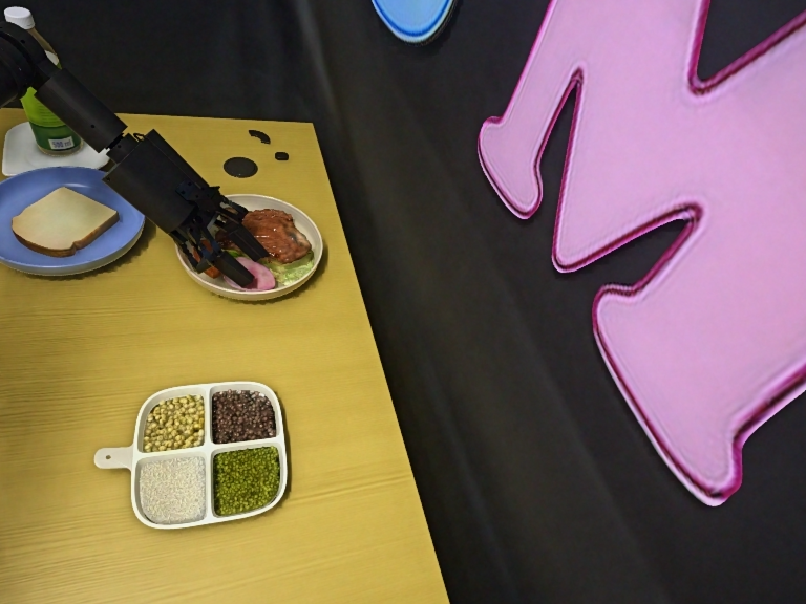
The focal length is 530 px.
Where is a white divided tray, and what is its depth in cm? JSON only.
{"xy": [130, 458], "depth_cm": 55.9}
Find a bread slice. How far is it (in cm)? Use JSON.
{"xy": [47, 223], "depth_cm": 73.3}
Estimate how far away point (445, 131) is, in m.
0.597
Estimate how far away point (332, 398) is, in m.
0.680
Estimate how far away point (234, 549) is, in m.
0.544
